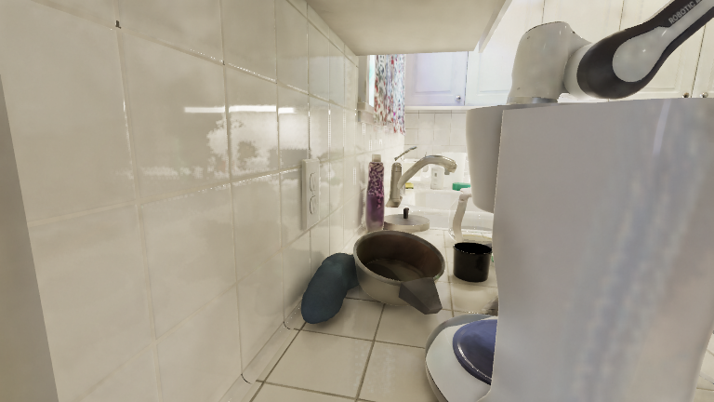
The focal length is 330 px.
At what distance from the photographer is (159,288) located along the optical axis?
0.835 feet

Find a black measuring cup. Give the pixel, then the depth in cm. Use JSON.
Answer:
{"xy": [467, 254], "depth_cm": 64.4}

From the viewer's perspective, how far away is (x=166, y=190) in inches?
10.09

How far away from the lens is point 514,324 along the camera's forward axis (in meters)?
0.25

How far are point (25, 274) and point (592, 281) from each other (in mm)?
307

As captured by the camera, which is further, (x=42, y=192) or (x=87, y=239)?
(x=87, y=239)

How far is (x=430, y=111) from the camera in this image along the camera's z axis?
233.8cm

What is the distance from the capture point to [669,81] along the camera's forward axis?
1766mm

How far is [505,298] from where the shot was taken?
0.849ft

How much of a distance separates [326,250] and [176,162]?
1.449 ft

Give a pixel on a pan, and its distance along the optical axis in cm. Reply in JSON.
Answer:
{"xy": [388, 257], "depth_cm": 67.9}

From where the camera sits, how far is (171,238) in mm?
264

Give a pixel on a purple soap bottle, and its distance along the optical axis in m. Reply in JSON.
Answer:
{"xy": [376, 188], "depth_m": 0.973}

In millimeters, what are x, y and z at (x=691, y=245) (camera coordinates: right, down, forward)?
(192, 25, 191)

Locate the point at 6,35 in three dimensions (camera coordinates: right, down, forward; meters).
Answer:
(-0.165, -0.078, 0.156)

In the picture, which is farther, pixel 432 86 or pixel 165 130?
pixel 432 86

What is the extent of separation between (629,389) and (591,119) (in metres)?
0.18

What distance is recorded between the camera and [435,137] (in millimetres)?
2363

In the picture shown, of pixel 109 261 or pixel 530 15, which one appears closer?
pixel 109 261

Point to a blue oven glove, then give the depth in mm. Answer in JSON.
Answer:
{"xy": [326, 277], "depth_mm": 534}

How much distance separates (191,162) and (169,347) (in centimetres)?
15.2
